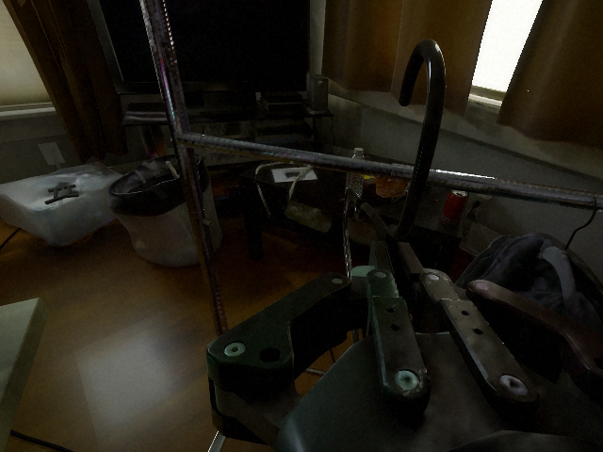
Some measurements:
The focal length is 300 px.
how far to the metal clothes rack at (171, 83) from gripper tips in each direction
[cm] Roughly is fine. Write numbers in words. Left by twenty-four centimetres, up by twelve centimetres, forward by twenty-eight centimetres.
